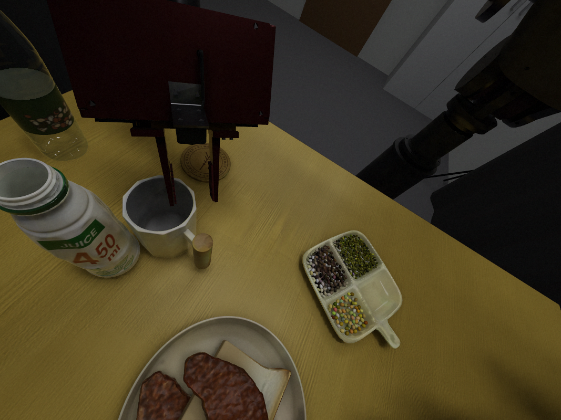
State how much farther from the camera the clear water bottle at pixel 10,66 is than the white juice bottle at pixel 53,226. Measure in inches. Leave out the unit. 2.1
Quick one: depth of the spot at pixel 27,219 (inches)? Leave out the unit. 5.4
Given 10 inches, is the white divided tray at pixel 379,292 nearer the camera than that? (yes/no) no
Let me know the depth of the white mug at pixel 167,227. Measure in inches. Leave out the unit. 12.9
